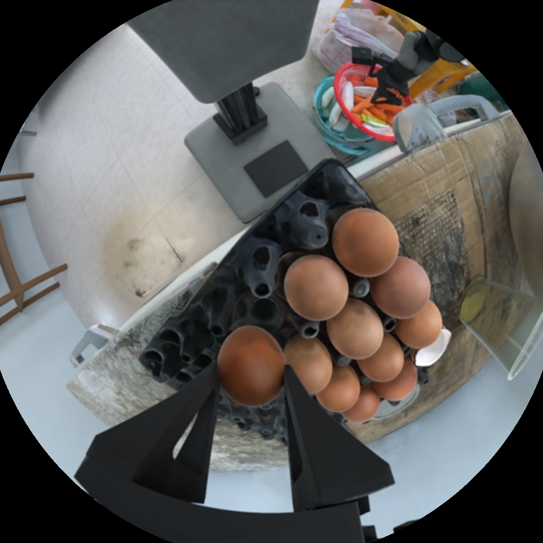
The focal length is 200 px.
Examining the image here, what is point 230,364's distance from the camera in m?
0.086

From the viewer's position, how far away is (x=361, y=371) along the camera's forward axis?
0.502 feet

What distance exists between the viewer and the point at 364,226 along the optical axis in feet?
0.288

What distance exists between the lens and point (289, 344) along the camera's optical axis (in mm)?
146

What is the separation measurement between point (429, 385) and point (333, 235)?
40.2cm

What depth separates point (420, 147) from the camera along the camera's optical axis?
5.60 inches

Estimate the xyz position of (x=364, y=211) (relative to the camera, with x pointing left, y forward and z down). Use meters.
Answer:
(-0.049, 0.095, -0.032)

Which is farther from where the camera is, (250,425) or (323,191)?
(250,425)

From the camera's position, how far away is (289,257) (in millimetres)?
138

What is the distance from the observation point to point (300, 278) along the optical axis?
0.102m

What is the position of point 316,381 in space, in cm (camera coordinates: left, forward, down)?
(-3.0, 11.7, 7.4)

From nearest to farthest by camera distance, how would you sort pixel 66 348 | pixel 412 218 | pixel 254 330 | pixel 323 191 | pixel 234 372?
pixel 234 372, pixel 254 330, pixel 323 191, pixel 412 218, pixel 66 348

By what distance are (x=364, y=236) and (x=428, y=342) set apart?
0.100 meters

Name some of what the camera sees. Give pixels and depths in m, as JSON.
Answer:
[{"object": "egg", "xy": [239, 374], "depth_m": 0.082}, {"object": "clear plastic cup", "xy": [484, 299], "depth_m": 0.147}]

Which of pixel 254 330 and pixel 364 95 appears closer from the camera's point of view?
pixel 254 330

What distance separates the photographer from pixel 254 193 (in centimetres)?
70.6

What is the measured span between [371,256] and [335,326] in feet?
0.185

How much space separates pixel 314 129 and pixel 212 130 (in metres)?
0.395
